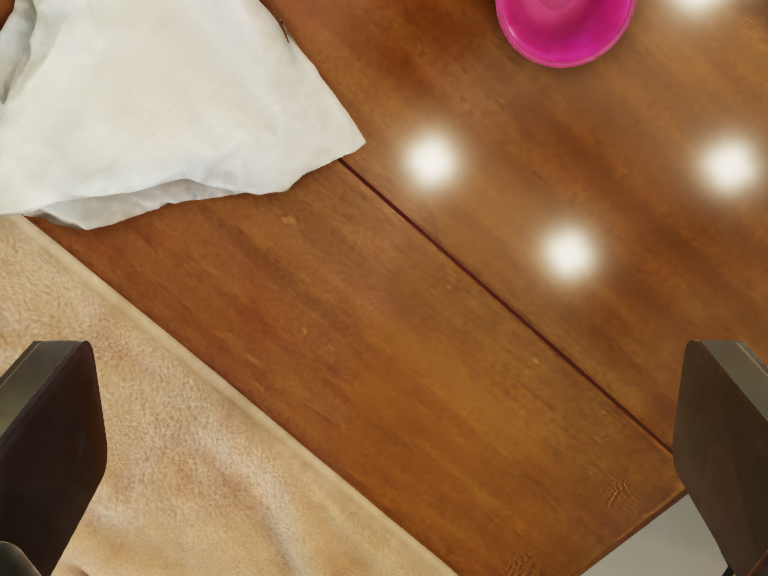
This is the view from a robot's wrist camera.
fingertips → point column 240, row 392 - 0.37 m
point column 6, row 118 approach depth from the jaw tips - 0.27 m
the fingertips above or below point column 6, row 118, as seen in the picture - below
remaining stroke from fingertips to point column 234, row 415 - 0.32 m
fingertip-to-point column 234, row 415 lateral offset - left by 0.08 m
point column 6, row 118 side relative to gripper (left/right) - left
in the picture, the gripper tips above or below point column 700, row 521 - above
